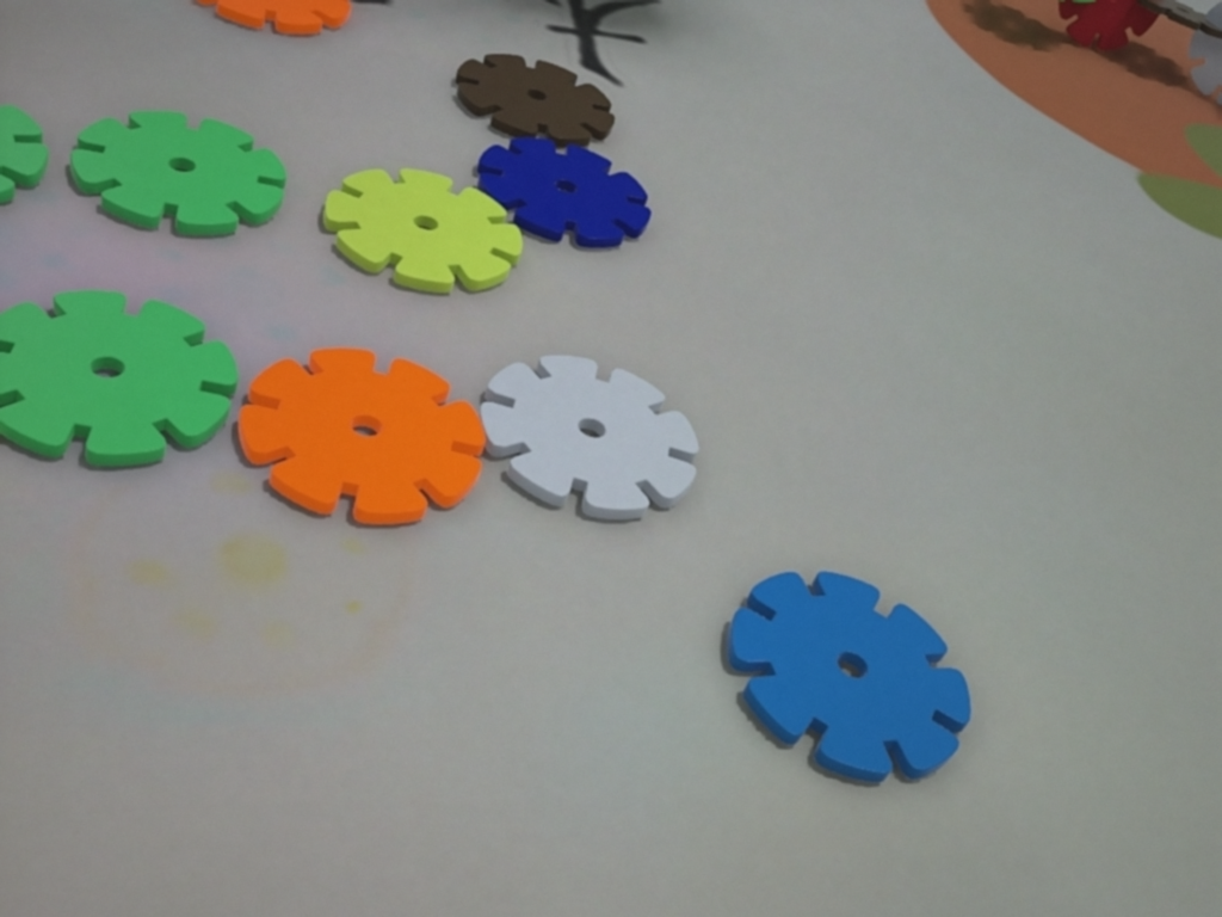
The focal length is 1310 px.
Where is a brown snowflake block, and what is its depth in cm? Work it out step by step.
Location: (548, 88)
Endpoints: (456, 83), (615, 117)
Span in the image = √((615 − 456)² + (117 − 83)²) = 163 px
Real span ≈ 3.3 cm
Distance = focal length × real span / span in the image = 1310 × 3.3 / 163 = 26.5 cm
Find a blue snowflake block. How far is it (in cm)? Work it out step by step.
Location: (908, 730)
Endpoints: (741, 607), (958, 746)
Span in the image = √((958 − 741)² + (746 − 607)²) = 258 px
Real span ≈ 3.2 cm
Distance = focal length × real span / span in the image = 1310 × 3.2 / 258 = 16.2 cm
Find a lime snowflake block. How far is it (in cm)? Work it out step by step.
Location: (360, 220)
Endpoints: (324, 205), (520, 254)
Span in the image = √((520 − 324)² + (254 − 205)²) = 202 px
Real span ≈ 3.3 cm
Distance = focal length × real span / span in the image = 1310 × 3.3 / 202 = 21.4 cm
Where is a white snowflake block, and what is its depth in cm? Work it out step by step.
Location: (545, 459)
Endpoints: (482, 404), (695, 470)
Span in the image = √((695 − 482)² + (470 − 404)²) = 223 px
Real span ≈ 3.2 cm
Distance = focal length × real span / span in the image = 1310 × 3.2 / 223 = 18.8 cm
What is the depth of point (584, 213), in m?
0.236
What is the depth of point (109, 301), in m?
0.182
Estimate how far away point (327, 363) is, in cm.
18.5
